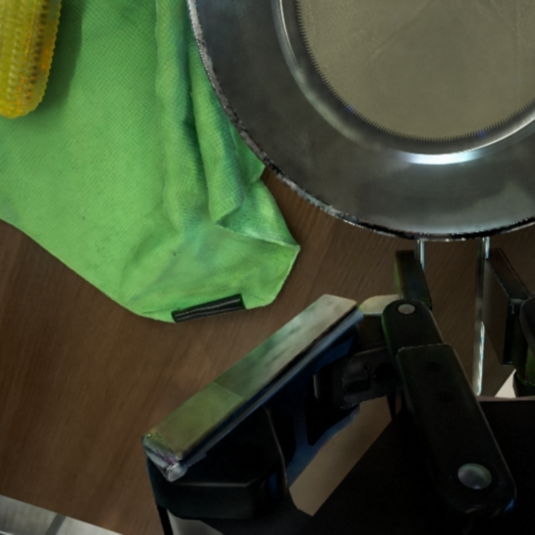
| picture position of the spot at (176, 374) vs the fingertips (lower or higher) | lower |
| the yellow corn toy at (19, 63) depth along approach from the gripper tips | 119 mm |
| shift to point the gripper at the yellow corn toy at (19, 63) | left: 200 mm and up: 57 mm |
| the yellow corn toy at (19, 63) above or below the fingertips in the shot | above |
